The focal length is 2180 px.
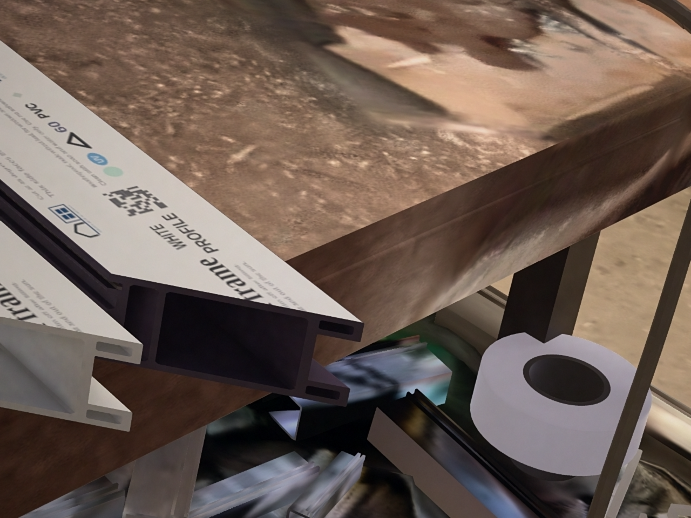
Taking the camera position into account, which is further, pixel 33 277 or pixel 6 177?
pixel 6 177

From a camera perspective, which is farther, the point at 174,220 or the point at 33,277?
the point at 174,220

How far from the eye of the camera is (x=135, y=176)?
2.963ft

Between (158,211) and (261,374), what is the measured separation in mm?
80

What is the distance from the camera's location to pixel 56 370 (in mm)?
818

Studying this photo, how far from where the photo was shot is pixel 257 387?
2.805 feet

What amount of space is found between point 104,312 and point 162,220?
0.076 m

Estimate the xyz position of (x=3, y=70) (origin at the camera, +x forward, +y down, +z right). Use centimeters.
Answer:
(96.3, -8.3, -15.1)

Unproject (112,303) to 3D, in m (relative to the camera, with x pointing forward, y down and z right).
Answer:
(0.843, 0.017, -0.090)

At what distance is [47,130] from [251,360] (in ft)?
0.463

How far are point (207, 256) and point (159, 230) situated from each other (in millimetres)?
25

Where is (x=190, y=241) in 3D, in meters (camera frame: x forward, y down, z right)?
(0.866, -0.007, -0.062)

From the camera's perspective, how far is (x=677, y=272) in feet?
4.030

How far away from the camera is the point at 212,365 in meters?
0.859

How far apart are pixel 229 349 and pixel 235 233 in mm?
47

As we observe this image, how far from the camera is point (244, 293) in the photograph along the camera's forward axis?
839 millimetres

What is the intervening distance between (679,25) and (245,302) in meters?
0.456

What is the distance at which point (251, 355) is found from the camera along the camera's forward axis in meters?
0.870

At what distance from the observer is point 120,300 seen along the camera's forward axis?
840mm

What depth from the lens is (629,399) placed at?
1272mm

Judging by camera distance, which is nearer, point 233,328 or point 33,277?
point 33,277
